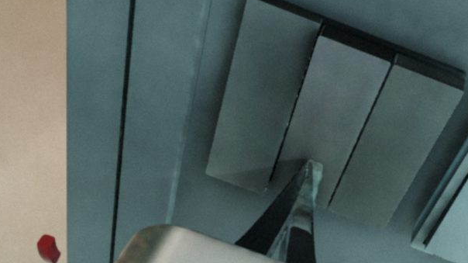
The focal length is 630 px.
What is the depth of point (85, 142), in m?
0.289
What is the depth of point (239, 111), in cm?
25.7
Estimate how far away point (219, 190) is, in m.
0.306
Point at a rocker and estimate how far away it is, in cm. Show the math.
Position in the image: (251, 120)
Edge pixels: (227, 81), (295, 103)
Size in pixels = sqrt((295 - 227)^2 + (103 - 81)^2) = 71 px
Real size ≈ 2.8 cm
Depth = focal length * real size / size in pixels = 630 * 2.8 / 71 = 24.8 cm
